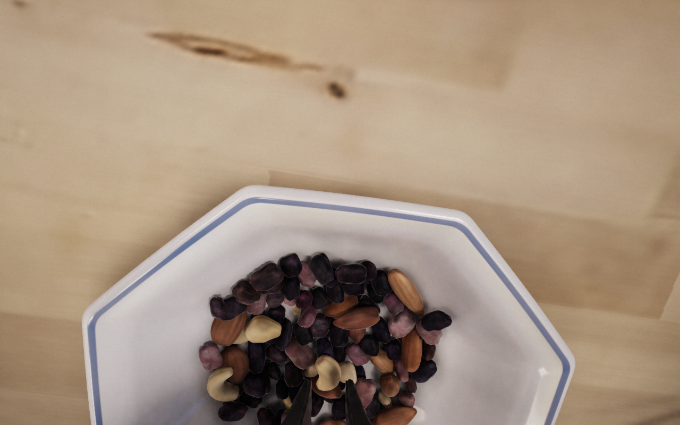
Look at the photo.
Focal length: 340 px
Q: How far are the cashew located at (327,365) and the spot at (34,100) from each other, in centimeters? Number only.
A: 16.2
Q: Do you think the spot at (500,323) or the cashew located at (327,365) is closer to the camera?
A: spot at (500,323)
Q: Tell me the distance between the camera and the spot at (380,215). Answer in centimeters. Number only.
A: 10.2
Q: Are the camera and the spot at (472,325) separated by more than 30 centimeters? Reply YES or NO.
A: NO.
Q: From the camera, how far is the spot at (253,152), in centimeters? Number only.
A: 14.4
